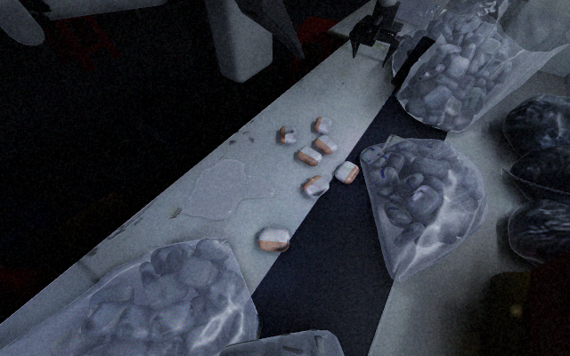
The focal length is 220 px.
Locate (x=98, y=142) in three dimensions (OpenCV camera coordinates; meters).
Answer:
(-1.367, -0.258, 1.580)

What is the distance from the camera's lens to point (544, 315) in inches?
11.18

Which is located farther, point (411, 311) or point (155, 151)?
point (155, 151)

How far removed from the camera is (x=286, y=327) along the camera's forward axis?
1.165ft

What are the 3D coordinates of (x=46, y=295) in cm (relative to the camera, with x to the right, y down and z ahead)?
(-40.8, 20.2, 37.0)

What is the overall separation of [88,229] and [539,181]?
1538mm

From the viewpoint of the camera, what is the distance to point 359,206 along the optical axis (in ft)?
1.61

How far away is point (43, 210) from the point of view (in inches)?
44.64

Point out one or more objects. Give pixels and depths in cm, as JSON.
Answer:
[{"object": "small rounded block", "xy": [272, 236], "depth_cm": 42.0}, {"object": "flat clear bag", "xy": [207, 197], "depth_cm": 48.5}]

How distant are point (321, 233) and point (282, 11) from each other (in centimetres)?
37.8

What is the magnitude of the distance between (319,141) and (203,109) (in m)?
0.80

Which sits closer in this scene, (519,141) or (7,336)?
(7,336)

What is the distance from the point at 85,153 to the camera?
1.52 metres

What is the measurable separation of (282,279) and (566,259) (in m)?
0.41

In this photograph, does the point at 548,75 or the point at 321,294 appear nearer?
the point at 321,294

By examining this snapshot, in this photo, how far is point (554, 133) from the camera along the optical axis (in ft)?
1.65

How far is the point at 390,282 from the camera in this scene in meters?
0.40

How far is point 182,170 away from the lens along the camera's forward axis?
116.9 centimetres
